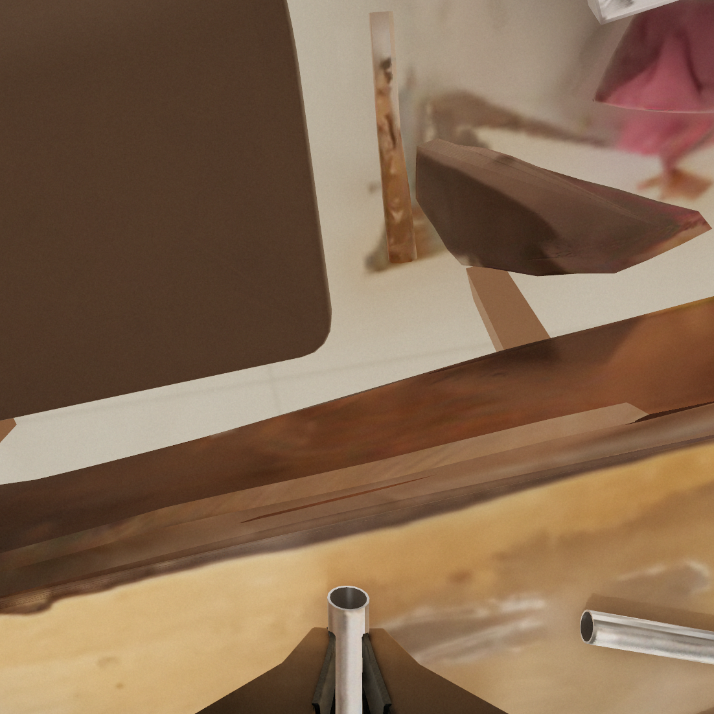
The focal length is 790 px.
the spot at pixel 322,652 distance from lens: 150 mm.
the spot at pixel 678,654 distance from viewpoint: 186 mm.
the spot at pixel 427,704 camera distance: 118 mm.
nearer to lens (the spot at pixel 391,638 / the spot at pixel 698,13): The spot at pixel 391,638.
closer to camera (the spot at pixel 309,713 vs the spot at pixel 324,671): The spot at pixel 309,713.
